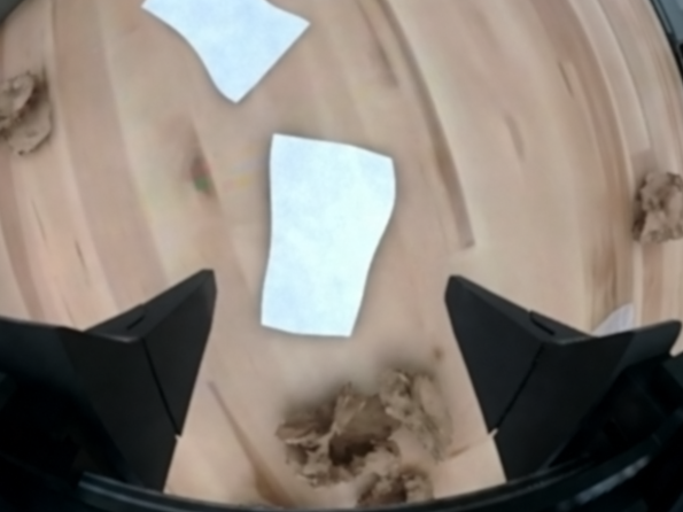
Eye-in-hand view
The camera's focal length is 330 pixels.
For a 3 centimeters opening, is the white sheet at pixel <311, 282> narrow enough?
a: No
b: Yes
a
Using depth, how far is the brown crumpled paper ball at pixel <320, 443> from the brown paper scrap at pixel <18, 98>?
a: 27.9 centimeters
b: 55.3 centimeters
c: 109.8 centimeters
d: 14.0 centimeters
a
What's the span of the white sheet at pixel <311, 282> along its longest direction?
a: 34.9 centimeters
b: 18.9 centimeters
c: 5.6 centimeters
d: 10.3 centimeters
d
